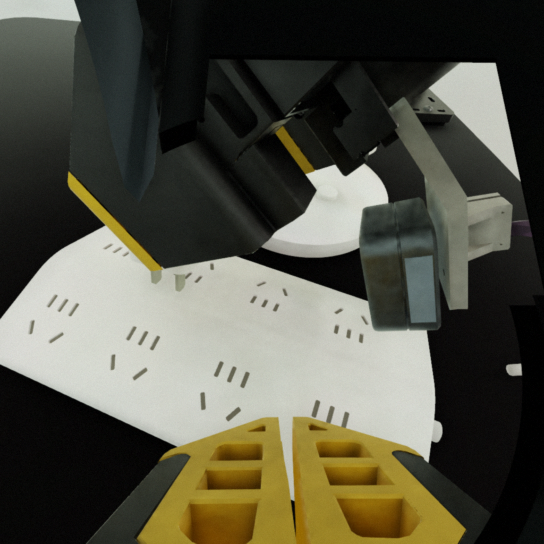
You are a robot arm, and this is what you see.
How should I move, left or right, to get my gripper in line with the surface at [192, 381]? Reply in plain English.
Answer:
From the hand's current position, the surface at [192, 381] is to the left.
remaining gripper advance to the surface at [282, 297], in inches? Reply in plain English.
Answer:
The forward offset of the surface at [282, 297] from the gripper's fingertips along the gripper's axis is 3.0 in.
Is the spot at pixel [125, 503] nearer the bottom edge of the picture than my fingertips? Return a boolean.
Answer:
True.
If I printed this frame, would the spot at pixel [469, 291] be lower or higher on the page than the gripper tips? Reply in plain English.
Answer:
The spot at pixel [469, 291] is higher in the frame.
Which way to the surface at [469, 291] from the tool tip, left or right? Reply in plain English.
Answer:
In the photo, the surface at [469, 291] is found to the right of the gripper.
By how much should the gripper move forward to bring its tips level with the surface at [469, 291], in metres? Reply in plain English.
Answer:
The approach-axis offset between the TCP and the surface at [469, 291] is 0.134 m.
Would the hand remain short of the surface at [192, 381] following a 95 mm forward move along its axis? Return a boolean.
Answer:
false
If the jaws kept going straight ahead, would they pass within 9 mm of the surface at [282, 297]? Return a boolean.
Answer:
false
